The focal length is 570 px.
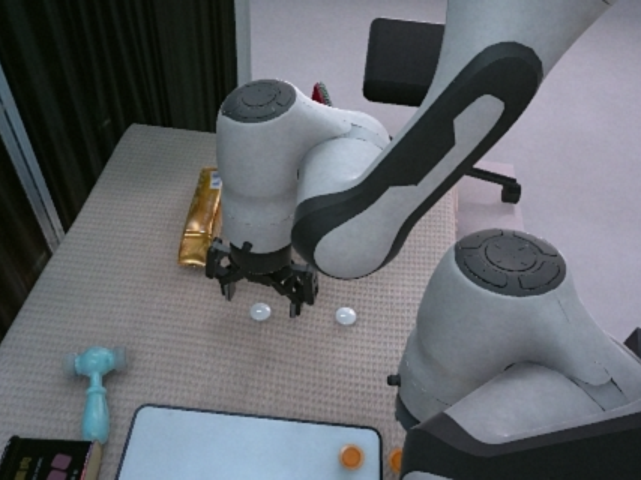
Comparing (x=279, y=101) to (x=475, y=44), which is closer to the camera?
(x=475, y=44)

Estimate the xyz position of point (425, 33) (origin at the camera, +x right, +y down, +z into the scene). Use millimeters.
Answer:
(339, -668, 1850)

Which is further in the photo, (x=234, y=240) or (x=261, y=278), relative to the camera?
(x=261, y=278)

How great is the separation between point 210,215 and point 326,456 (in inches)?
15.11

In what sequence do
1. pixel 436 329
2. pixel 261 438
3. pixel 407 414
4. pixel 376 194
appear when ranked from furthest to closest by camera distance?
pixel 261 438 > pixel 407 414 > pixel 376 194 > pixel 436 329

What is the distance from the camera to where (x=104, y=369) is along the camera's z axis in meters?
0.695

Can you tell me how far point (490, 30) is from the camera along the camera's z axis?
403 mm

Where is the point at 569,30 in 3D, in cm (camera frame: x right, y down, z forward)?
(17.8, -15.0, 41.3)

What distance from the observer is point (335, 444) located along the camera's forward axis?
2.210ft

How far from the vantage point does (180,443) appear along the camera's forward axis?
660 mm

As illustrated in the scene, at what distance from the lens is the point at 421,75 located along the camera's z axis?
1.676m

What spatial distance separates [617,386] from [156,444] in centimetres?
50.5

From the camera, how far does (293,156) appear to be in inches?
21.40

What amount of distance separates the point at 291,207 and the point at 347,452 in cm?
29.4

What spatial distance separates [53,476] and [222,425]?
189mm

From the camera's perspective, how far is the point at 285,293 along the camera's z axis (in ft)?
2.335

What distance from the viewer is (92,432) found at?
63.6 centimetres
